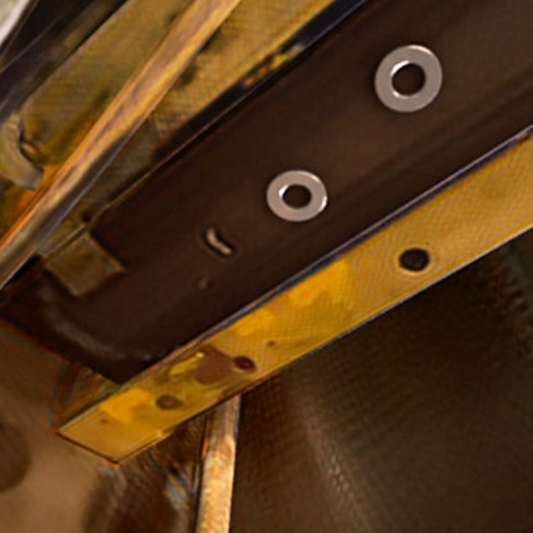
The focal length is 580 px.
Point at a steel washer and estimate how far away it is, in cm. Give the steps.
Pixel: (316, 191)
Edges: (267, 194), (326, 194)
Span in the image = 326 - 267 = 59 px
Physical span ≈ 2.3 cm
Distance from the camera = focal length · physical span / span in the image = 580 · 2.3 / 59 = 22.6 cm
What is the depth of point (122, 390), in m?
0.31
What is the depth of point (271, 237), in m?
0.24
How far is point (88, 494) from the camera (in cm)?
33.2
